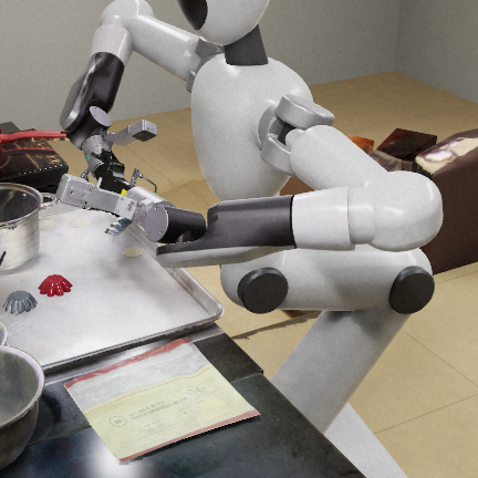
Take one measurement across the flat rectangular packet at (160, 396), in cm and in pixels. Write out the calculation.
True size ≈ 23.4 cm
Edges: (88, 422), (222, 375)
Size in pixels = √((222 - 88)² + (422 - 375)²) = 142 px
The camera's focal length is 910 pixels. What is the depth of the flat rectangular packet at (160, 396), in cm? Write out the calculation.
Distance = focal length · true size / size in pixels = 910 · 23.4 / 142 = 150.0 cm
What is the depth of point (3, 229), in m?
1.783
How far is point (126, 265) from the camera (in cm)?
185.7
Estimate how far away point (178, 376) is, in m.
1.503
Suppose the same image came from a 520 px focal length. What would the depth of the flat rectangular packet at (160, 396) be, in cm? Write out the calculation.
Distance = focal length · true size / size in pixels = 520 · 23.4 / 142 = 85.7 cm
